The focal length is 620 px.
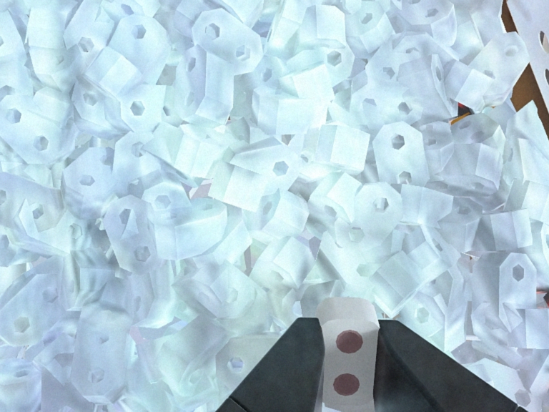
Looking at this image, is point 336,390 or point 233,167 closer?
point 336,390

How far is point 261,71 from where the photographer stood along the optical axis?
0.145 meters

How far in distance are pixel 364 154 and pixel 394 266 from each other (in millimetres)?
25

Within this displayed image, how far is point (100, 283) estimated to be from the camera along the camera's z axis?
134 millimetres

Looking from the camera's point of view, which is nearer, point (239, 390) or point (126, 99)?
point (239, 390)

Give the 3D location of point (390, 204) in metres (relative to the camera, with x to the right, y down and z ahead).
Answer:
(0.025, 0.000, 0.134)

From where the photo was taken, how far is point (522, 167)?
141mm

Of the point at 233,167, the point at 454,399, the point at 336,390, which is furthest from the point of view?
the point at 233,167

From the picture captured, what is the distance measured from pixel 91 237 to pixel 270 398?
7.9cm

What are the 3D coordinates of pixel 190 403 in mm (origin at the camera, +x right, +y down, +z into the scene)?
(-18, 42, 133)

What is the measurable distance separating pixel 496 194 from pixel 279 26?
64 millimetres

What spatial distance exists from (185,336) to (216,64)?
0.059m

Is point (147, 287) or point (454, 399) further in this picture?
point (147, 287)

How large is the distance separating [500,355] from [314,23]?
0.083 m

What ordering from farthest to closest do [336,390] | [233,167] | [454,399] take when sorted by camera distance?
[233,167], [336,390], [454,399]

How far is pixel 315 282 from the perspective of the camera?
13.7 centimetres

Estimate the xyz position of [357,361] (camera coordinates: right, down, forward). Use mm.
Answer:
(14, 26, 105)

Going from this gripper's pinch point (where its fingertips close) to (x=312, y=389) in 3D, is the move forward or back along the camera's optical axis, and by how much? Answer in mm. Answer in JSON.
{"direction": "back", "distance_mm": 32}

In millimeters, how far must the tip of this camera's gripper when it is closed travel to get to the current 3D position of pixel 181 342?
36

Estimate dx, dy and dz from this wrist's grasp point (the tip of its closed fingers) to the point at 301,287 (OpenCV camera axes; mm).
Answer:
(-6, -7, 24)

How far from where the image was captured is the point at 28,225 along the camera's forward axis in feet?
0.433

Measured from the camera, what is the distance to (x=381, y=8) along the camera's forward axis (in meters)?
0.145

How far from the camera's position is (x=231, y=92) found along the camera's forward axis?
0.139 m

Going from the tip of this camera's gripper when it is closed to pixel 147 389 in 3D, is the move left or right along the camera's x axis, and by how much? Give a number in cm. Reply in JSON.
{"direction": "left", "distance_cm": 3.8}

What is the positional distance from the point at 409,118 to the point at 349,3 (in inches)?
1.22

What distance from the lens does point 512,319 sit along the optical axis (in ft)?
0.426

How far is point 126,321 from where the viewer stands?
13.3 cm
